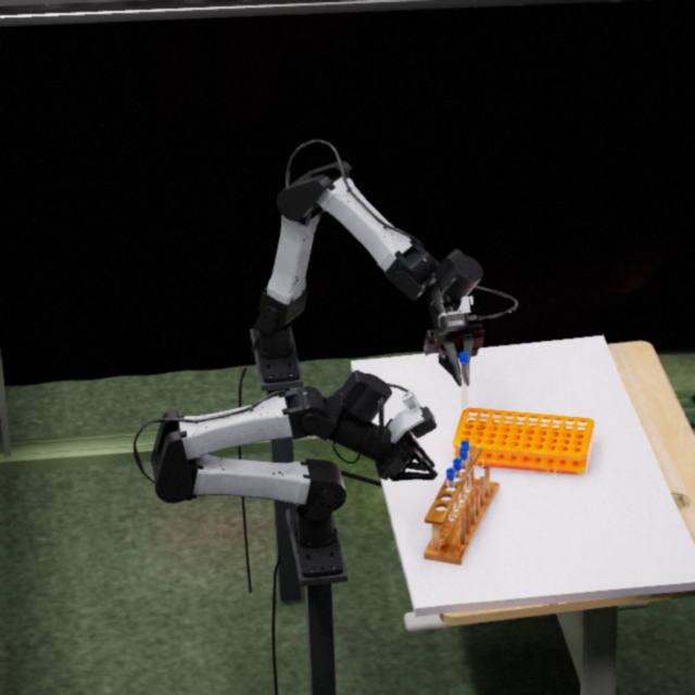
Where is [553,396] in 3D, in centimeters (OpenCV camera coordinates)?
(38.4, 9.2, 475.4)

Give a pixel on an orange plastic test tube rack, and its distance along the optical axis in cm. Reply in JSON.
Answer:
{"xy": [513, 453], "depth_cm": 453.0}

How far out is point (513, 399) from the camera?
475.2cm

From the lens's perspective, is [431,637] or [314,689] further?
[431,637]

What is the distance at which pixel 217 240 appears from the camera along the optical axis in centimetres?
577.8

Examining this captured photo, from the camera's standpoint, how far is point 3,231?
5692 millimetres

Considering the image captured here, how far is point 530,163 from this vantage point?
5.743m

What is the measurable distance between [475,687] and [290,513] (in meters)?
0.721

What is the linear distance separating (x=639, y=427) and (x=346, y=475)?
1059mm

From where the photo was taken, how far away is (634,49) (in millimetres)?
5615

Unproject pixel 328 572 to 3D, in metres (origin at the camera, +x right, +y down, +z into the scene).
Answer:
(-0.032, 0.379, 4.287)

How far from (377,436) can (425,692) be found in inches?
34.67

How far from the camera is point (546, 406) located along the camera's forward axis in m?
4.727

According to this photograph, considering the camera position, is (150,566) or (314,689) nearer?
(314,689)

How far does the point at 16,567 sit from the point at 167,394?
2.346 ft

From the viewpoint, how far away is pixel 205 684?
4.967 meters

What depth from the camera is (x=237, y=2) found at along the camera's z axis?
2.993 metres

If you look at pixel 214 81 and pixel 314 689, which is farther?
pixel 214 81
